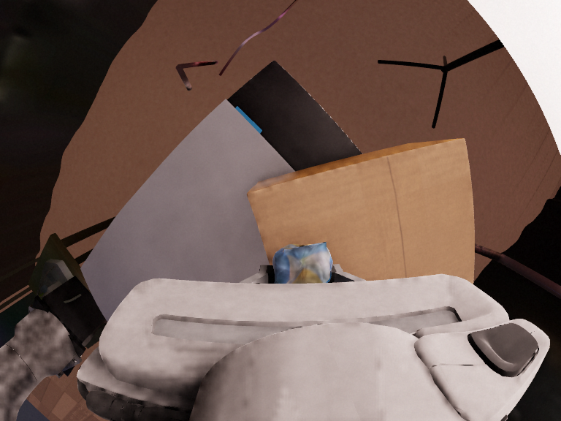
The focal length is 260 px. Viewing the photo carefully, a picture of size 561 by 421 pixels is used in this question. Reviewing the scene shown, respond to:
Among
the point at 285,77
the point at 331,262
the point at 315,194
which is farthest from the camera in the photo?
the point at 285,77

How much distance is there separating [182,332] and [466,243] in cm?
27.0

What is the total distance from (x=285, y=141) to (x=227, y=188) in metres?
0.10

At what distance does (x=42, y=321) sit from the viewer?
35.2 cm

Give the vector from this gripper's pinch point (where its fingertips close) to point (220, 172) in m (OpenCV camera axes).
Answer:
(-0.094, -0.098, 0.138)

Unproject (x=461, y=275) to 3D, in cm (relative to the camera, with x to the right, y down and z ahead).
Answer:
(20.0, 7.1, 22.9)

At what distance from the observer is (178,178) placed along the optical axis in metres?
0.33

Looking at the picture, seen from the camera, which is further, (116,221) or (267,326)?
(116,221)

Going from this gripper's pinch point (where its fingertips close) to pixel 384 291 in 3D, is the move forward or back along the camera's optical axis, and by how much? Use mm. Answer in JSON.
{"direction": "back", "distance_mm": 68}

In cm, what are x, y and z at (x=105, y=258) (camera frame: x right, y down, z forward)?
(-29.3, 8.0, 35.6)

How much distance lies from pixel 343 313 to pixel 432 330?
0.04m

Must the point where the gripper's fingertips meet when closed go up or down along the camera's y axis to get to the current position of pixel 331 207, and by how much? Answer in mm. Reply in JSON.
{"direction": "up", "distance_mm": 51}

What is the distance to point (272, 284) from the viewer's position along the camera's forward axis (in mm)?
138

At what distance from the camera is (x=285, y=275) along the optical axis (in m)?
0.16

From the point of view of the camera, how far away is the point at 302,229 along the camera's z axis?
0.21 m

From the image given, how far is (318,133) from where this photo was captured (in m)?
0.32

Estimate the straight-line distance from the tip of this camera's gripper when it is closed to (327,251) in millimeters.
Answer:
41

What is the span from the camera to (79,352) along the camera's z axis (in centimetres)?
39.8

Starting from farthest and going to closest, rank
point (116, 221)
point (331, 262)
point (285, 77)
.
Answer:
1. point (116, 221)
2. point (285, 77)
3. point (331, 262)

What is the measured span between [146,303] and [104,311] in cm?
40.2

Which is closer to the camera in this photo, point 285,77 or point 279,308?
point 279,308

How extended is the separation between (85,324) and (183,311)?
0.58m

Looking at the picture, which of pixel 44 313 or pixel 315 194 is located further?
pixel 44 313

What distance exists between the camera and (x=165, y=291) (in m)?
0.12

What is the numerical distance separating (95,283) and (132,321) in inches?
15.40

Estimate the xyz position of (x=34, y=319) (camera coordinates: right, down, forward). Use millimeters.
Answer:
(-548, 243, 346)

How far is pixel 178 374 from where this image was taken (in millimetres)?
71
